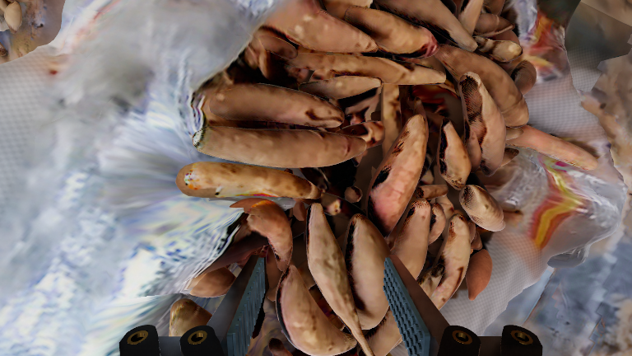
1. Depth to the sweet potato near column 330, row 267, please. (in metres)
The camera is 0.184 metres from the sweet potato near column 330, row 267.
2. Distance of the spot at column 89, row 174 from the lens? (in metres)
Close to 0.145 metres.
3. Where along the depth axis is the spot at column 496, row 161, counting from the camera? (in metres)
Somewhere near 0.269 metres.
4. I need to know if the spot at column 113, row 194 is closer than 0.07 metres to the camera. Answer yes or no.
No.
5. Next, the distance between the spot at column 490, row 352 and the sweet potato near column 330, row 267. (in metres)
About 0.104 metres apart.
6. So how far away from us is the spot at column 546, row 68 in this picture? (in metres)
I'd say 0.277 metres.
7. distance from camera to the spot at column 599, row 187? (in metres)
Somewhere near 0.281 metres.
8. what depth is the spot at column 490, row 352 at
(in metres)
It's roughly 0.092 metres from the lens.
